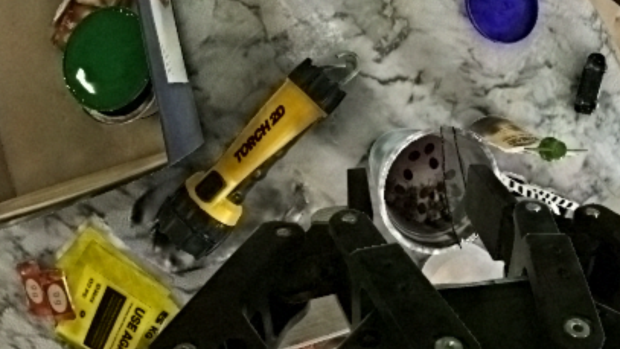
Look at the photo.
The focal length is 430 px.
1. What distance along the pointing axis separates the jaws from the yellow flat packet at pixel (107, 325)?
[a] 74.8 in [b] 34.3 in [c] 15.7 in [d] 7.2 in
d
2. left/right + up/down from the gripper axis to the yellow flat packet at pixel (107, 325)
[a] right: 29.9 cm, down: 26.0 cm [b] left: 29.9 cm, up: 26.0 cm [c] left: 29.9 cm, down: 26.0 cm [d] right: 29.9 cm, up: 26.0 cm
c
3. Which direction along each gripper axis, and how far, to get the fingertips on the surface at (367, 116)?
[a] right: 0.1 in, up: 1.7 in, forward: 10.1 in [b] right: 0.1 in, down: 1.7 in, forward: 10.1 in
b
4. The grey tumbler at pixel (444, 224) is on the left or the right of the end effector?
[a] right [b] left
a
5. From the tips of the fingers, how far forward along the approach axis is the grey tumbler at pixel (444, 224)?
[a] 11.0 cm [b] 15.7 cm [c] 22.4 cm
b
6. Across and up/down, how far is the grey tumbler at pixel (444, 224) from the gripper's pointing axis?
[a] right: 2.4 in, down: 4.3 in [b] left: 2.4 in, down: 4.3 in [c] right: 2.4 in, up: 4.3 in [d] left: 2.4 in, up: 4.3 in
a
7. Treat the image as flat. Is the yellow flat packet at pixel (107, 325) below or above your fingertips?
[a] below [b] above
a
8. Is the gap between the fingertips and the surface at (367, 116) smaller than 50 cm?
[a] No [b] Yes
b
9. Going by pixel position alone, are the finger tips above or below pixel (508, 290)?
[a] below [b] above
b
